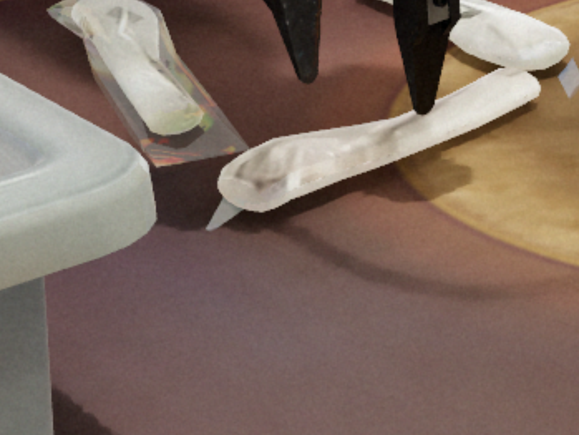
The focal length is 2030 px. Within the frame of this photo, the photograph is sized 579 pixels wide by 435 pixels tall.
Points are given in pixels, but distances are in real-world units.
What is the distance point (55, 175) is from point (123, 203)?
0.019m

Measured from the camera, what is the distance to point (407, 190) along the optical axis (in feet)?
2.373

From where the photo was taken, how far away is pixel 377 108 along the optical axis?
2.642 feet

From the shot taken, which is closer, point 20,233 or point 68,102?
point 20,233

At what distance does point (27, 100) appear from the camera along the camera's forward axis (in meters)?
0.552

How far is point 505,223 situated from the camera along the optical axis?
687 millimetres

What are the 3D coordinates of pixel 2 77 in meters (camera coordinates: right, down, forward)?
(-0.081, -0.039, 0.576)

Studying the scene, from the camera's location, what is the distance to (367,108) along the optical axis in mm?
806

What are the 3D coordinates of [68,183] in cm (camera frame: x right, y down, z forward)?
(-5.3, -0.8, 49.2)

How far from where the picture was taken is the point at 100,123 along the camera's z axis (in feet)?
2.692

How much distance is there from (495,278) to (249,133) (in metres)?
0.175

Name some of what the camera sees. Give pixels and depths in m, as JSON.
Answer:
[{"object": "wrapped white spoon", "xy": [452, 117], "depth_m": 0.757}, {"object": "wrapped cutlery pack", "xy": [121, 22], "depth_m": 0.880}]

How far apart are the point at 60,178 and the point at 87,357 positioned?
138 millimetres

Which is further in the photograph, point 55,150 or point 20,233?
point 55,150

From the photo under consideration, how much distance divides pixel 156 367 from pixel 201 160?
173mm

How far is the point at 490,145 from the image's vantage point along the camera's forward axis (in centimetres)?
75.6

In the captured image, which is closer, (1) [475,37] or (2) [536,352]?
(2) [536,352]

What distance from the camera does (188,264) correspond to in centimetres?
68.1
